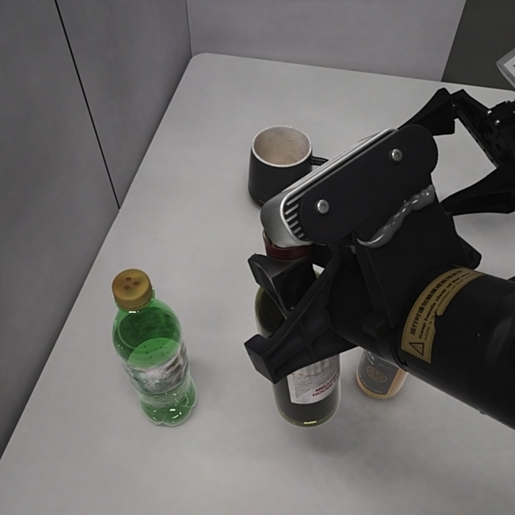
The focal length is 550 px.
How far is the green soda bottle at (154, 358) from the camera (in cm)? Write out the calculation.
True span: about 6.0 cm
Edges: (123, 368), (186, 348)
Span in the image = sqrt((186 - 123)^2 + (368 - 348)^2) = 66 px
Depth = focal length * true span / span in the image = 550 * 6.0 / 66 = 50.0 cm
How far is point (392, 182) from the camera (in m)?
0.243
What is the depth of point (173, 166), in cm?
85.6
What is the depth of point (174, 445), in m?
0.603
